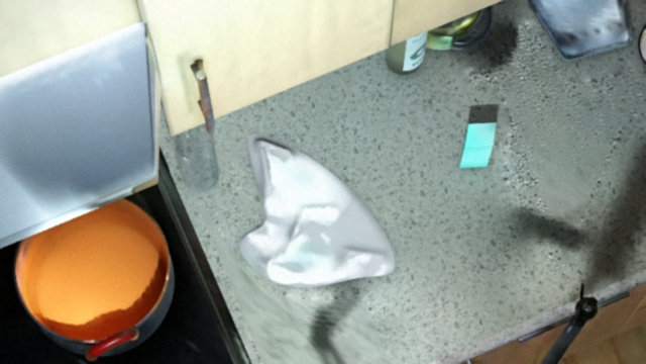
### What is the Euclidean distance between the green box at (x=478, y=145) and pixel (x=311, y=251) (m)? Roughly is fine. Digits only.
0.3

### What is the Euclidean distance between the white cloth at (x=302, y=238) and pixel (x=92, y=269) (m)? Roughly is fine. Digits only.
0.3

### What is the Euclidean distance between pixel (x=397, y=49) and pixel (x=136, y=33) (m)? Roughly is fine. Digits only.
1.0

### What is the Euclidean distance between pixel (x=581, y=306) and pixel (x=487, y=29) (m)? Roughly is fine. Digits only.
0.7

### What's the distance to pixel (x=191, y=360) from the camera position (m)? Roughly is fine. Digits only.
2.8

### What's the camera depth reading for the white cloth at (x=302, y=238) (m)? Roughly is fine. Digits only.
2.9

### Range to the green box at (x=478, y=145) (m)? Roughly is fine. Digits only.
2.9

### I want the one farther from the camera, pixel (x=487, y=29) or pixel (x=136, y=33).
pixel (x=487, y=29)

